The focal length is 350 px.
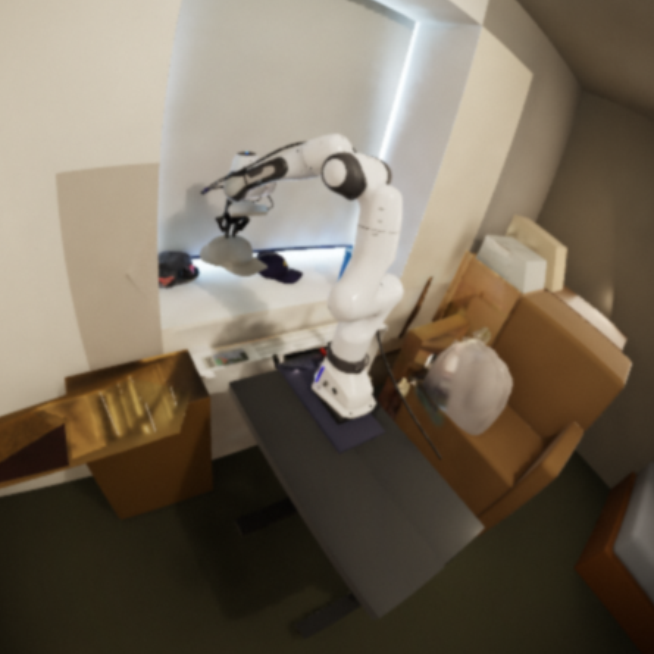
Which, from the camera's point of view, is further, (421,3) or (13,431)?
(421,3)

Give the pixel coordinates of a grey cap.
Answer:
(221,250)

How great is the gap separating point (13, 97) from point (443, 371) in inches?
78.72

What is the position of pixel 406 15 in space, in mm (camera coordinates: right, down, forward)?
(423, -1569, 1211)

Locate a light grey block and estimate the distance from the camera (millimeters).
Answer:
[510, 260], 1805 millimeters

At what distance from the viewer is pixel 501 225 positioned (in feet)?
6.937

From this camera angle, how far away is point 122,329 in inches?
41.66

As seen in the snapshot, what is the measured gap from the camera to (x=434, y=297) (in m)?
2.145

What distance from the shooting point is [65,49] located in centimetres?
46.4

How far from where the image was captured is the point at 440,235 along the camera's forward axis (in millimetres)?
1777

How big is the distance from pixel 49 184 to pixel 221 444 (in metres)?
1.396

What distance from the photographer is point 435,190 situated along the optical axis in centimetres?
153.3

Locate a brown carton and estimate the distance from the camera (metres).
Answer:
[135, 468], 1.094 metres

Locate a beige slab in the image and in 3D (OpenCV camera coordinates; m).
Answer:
(541,237), at (1.464, -0.619, 1.994)

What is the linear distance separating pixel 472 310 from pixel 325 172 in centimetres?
159.8

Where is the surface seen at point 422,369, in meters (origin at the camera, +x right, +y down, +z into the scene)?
(0.553, 0.243, 1.934)

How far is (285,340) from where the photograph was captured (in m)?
1.526

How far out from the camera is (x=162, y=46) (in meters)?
0.609

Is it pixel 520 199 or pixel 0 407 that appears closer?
pixel 0 407

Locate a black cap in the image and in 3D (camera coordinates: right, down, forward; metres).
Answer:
(275,269), at (-0.241, -0.271, 1.601)

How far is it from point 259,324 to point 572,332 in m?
1.640
